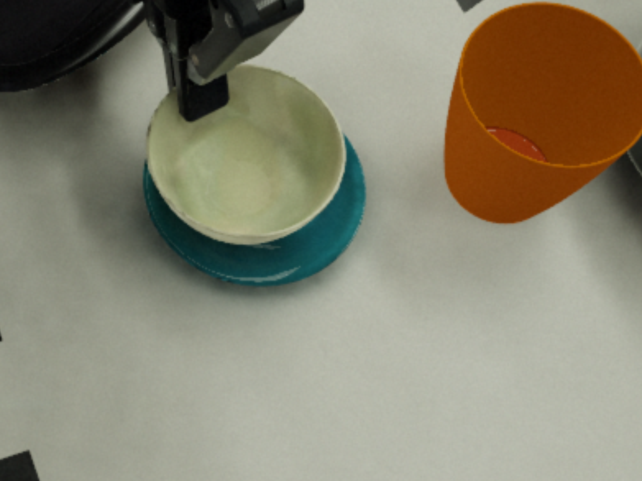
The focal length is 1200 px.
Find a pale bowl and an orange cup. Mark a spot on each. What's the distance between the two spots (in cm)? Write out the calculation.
Pale bowl: at (209, 171), depth ~ 52.8 cm
Orange cup: at (516, 81), depth ~ 53.7 cm
Gap across the image ~ 14.3 cm
Depth gap = 53.7 - 52.8 = 0.9 cm
Straight-line distance = sqrt(gap across the image**2 + depth gap**2) = sqrt(14.3**2 + 0.9**2) = 14.3 cm
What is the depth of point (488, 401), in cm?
50.9
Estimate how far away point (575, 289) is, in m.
0.532
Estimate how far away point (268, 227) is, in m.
0.513
